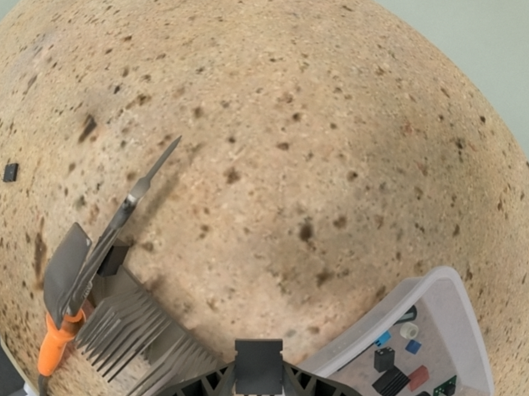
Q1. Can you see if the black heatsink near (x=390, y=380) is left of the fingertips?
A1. nope

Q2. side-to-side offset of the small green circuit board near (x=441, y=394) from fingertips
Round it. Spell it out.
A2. seventeen centimetres right

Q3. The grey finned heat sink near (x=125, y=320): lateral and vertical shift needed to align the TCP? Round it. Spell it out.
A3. eight centimetres left; one centimetre up

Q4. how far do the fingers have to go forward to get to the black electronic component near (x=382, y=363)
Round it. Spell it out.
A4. five centimetres

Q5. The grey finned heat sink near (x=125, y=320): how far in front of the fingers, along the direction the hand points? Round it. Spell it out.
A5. two centimetres

